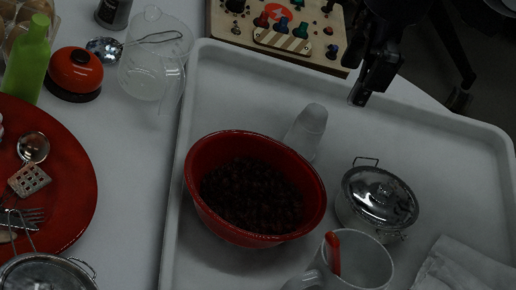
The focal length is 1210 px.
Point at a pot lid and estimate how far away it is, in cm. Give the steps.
Position in the image: (370, 200)
Endpoints: (344, 180), (415, 216)
Apparent size = sqrt((415 - 344)**2 + (216 - 180)**2) = 80 px
True size ~ 9.4 cm
Distance = focal length * true size / apparent size = 1210 * 9.4 / 80 = 142.2 cm
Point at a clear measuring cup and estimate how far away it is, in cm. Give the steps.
Position in the image: (146, 44)
Endpoints: (144, 99), (167, 13)
Apparent size = sqrt((167 - 144)**2 + (99 - 13)**2) = 89 px
True size ~ 10.8 cm
Distance = focal length * true size / apparent size = 1210 * 10.8 / 89 = 146.8 cm
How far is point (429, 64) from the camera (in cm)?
306.0
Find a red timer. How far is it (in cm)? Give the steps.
Position in the image: (75, 78)
Endpoints: (67, 101), (83, 48)
Apparent size = sqrt((83 - 67)**2 + (101 - 48)**2) = 55 px
True size ~ 6.5 cm
Distance = focal length * true size / apparent size = 1210 * 6.5 / 55 = 143.0 cm
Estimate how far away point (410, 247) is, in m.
1.43
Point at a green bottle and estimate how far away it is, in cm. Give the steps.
Position in the image: (35, 64)
Endpoints: (10, 51), (48, 62)
Apparent size = sqrt((48 - 10)**2 + (62 - 51)**2) = 40 px
True size ~ 4.3 cm
Distance = focal length * true size / apparent size = 1210 * 4.3 / 40 = 130.1 cm
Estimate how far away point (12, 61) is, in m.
1.32
